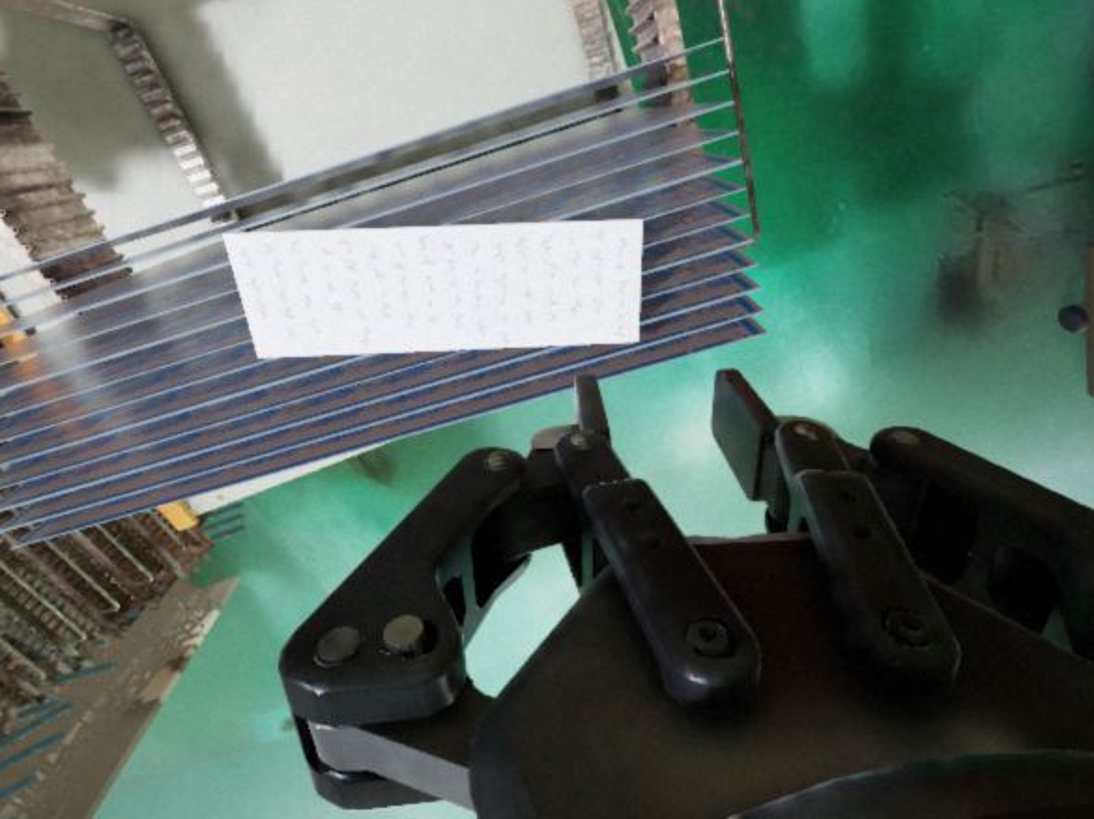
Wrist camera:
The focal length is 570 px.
> Confirm or deny: the paper sheet @ (300, 287) is wider than 3 cm.
Yes
> What's the real length of the paper sheet @ (300, 287), longest dimension?
21 cm
> Need depth of the paper sheet @ (300, 287) from the camera.
30 cm
